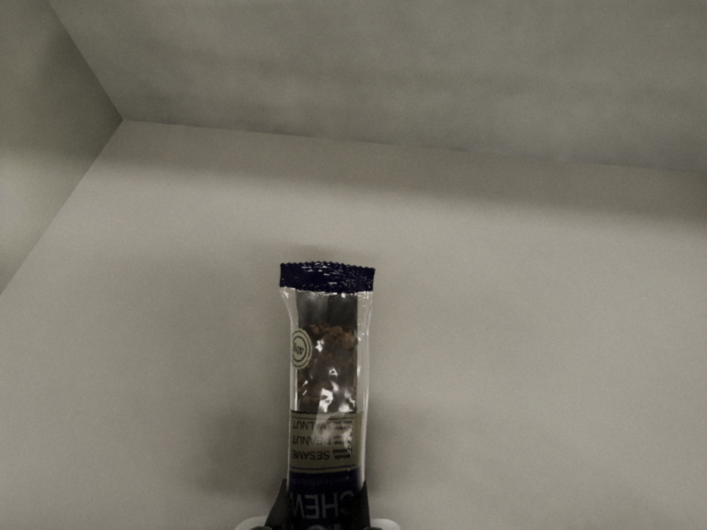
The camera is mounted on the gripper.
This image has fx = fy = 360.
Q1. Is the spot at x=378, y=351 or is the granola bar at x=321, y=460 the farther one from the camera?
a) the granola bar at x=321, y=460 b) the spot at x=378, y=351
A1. b)

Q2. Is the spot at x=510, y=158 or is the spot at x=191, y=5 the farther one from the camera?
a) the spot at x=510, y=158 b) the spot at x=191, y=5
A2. a)

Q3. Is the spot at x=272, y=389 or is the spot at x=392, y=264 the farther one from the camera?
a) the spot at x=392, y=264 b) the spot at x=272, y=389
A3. a)

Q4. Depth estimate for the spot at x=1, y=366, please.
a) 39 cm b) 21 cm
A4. b)

